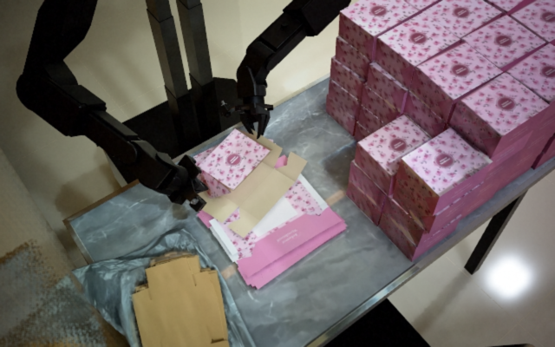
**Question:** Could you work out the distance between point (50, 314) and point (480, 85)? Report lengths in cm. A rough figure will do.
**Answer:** 100

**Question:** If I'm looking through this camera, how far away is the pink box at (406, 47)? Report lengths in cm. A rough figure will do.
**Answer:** 123

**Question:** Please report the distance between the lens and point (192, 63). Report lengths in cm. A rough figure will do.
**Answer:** 179

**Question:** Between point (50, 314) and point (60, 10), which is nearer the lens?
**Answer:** point (50, 314)

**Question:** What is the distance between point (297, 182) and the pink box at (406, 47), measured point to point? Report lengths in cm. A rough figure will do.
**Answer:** 43

